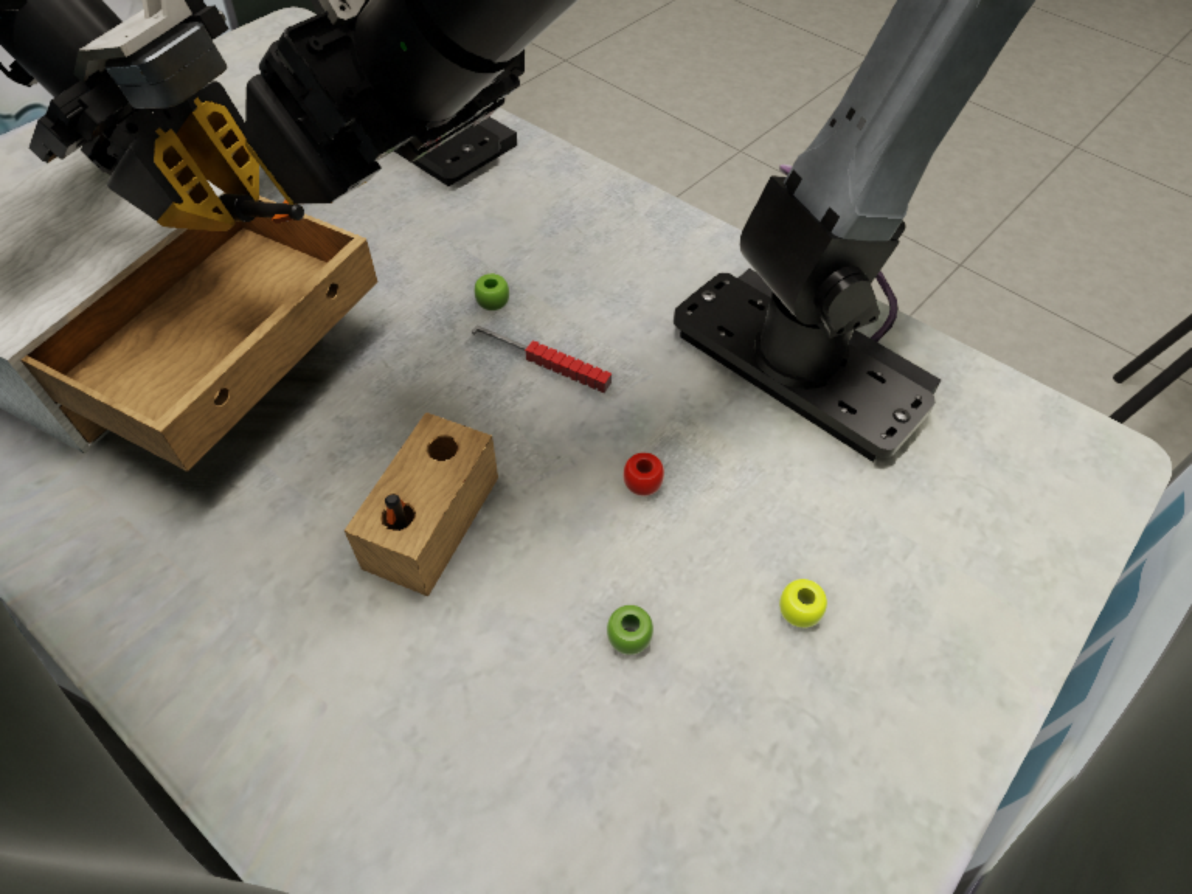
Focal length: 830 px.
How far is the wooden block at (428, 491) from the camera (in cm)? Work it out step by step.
Actual span: about 11.1 cm
Edges: (378, 576), (467, 427)
Apparent span = sqrt((467 - 378)^2 + (576 - 427)^2) = 174 px
Distance = focal length * actual span / apparent span = 830 * 11.1 / 174 = 52.9 cm
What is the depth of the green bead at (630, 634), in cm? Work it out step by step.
Actual span: about 2.9 cm
Edges: (630, 605), (630, 654)
Apparent span = 654 - 605 = 49 px
Distance = focal length * actual span / apparent span = 830 * 2.9 / 49 = 49.1 cm
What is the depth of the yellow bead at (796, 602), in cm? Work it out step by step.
Actual span: about 2.9 cm
Edges: (779, 602), (827, 602)
Apparent span = 827 - 779 = 48 px
Distance = focal length * actual span / apparent span = 830 * 2.9 / 48 = 50.1 cm
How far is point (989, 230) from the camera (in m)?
1.90
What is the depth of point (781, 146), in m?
2.07
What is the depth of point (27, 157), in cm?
79.8
